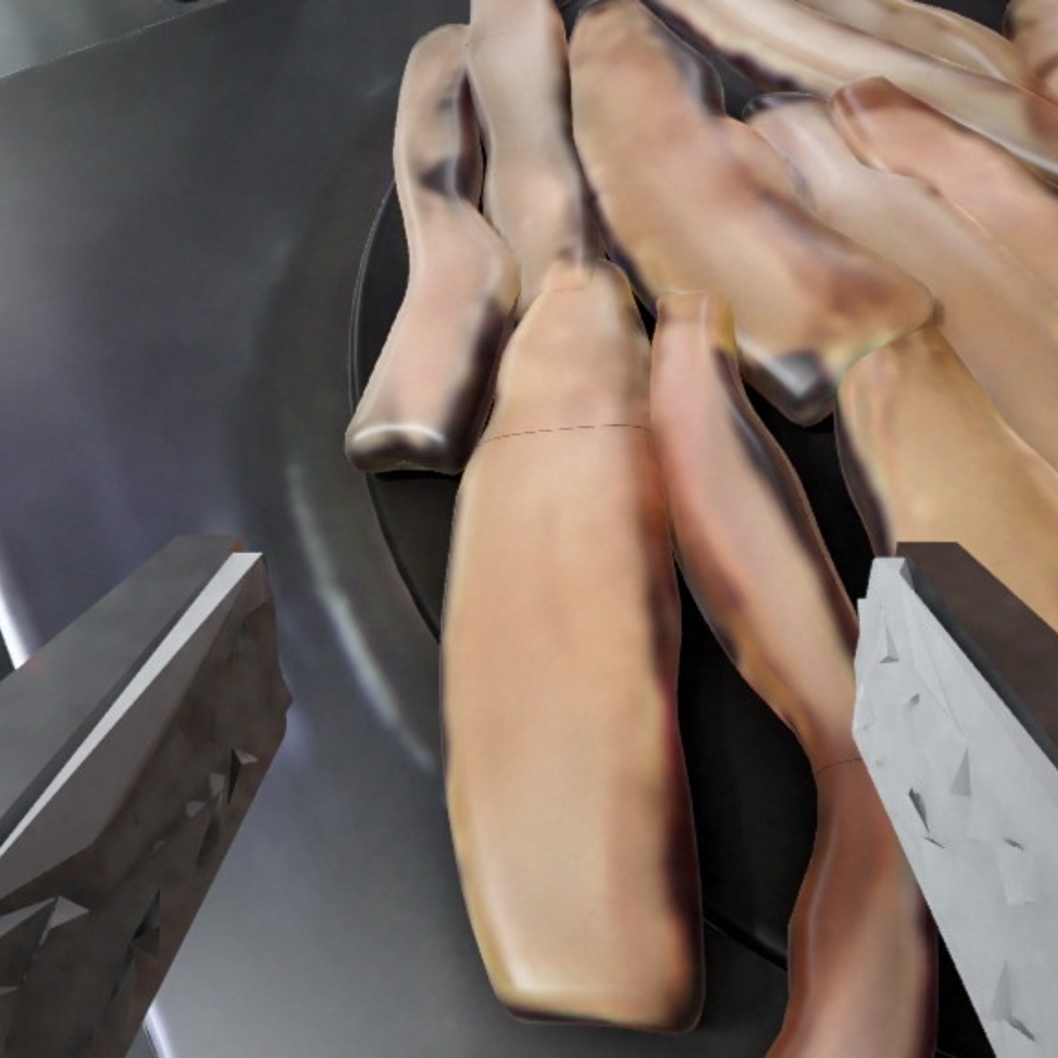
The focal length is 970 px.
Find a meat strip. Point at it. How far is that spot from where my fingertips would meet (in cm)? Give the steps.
Where the fingertips would meet: pixel (573, 643), depth ≈ 7.2 cm
Meat strip: pixel (574, 382), depth ≈ 17.2 cm
Ahead = object depth - fingertip depth = 17.2 - 7.2 = 10.0 cm
Right of the fingertips ≈ -0.4 cm
Down from the fingertips ≈ -3.4 cm
Total distance = sqrt(ahead^2 + right^2 + down^2) = sqrt(10.0^2 + (-0.4)^2 + (-3.4)^2) = 10.6 cm
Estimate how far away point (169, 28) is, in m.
0.268
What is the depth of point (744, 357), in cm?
17.9
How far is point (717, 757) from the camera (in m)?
0.149
